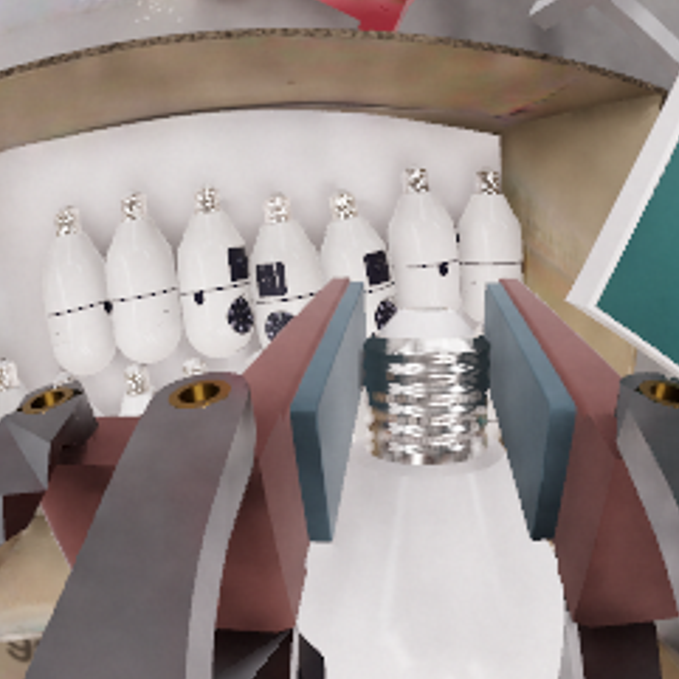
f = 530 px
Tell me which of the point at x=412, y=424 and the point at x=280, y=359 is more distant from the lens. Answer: point at x=412, y=424
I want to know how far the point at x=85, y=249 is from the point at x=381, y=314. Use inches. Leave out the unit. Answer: 11.1
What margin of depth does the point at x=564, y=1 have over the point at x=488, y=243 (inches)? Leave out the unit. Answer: 7.7
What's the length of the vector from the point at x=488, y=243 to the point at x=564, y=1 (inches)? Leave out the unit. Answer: 21.2
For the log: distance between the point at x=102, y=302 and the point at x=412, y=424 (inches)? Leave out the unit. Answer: 17.1
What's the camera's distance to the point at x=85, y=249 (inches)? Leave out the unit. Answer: 17.4
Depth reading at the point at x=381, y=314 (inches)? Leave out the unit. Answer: 19.0
